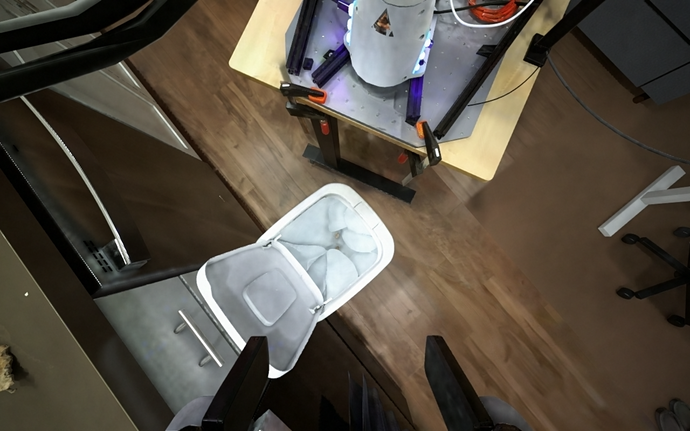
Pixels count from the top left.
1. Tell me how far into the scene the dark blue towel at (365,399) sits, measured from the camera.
54.9cm
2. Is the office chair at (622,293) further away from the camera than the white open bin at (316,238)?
yes
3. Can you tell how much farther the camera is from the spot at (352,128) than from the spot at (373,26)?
89.5cm
